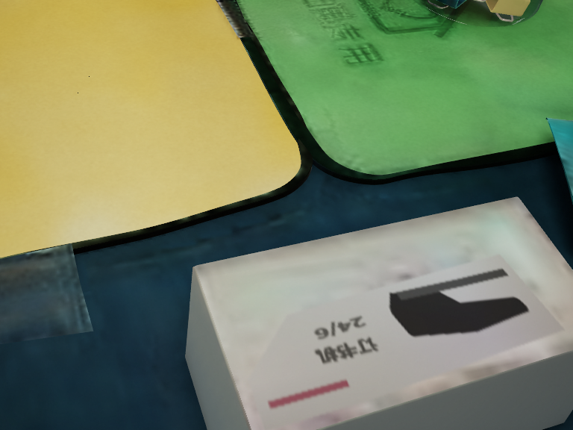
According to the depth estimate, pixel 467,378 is 243 millimeters from the camera.
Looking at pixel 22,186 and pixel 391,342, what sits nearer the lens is pixel 391,342.
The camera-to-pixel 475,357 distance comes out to 248 millimeters.
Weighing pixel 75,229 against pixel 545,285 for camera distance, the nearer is pixel 545,285.
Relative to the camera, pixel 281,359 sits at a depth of 242 millimeters.
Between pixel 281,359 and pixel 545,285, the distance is 97 millimeters.
